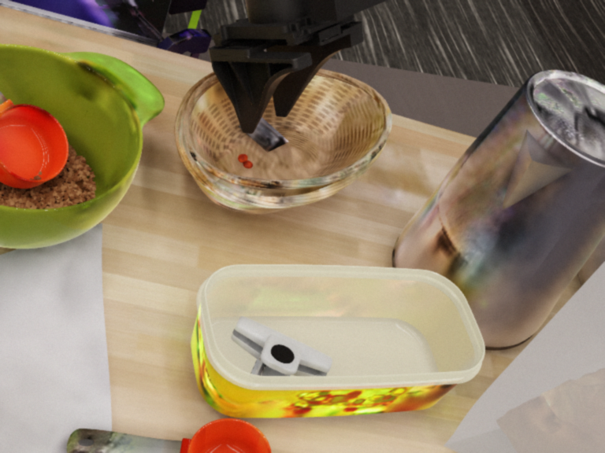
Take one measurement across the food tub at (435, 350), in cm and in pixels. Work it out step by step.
Actual size ≈ 23.8 cm
Opposite edges: (191, 340), (483, 340)
Size in pixels = 483 − 191 = 292 px
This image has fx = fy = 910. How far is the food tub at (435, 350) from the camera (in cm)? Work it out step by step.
Distance = focal length × actual size / size in pixels = 910 × 23.8 / 292 = 74.2 cm
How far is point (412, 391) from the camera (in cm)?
70.7
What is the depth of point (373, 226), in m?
0.882
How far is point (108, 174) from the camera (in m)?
0.769
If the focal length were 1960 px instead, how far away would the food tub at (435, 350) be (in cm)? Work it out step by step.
Distance = focal length × actual size / size in pixels = 1960 × 23.8 / 292 = 159.8 cm
